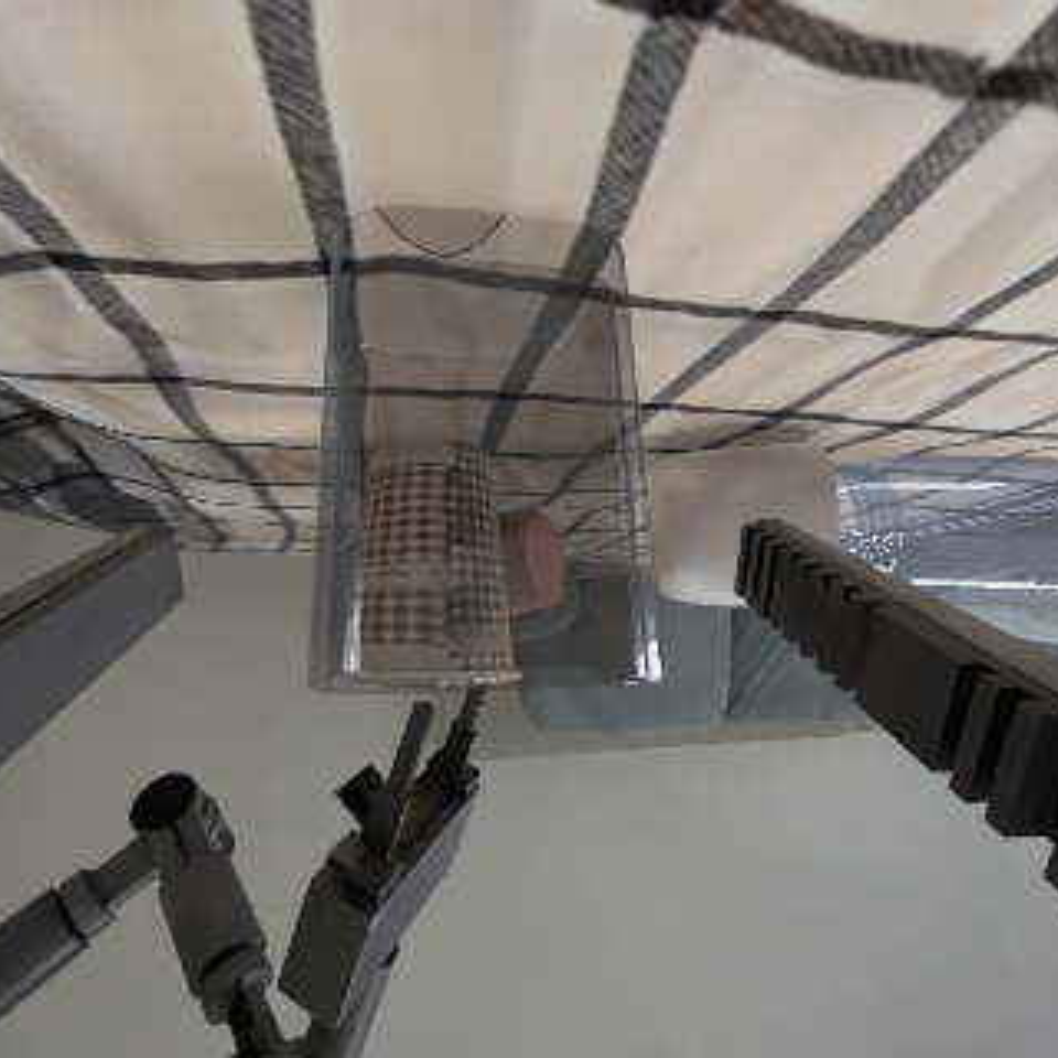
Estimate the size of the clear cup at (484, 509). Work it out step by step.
True span ≈ 8.2 cm
Opposite edges: (484, 211), (484, 691)
Span in pixels = 691 − 211 = 480 px
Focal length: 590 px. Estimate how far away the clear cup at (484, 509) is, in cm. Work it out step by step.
Depth = focal length × true span ÷ span in pixels = 590 × 8.2 ÷ 480 = 10.1 cm
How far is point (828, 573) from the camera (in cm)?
7.5
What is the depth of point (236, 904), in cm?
49.1
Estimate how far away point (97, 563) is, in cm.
7.8
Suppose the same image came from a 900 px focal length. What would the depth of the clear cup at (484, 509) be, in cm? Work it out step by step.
Depth = focal length × true span ÷ span in pixels = 900 × 8.2 ÷ 480 = 15.4 cm
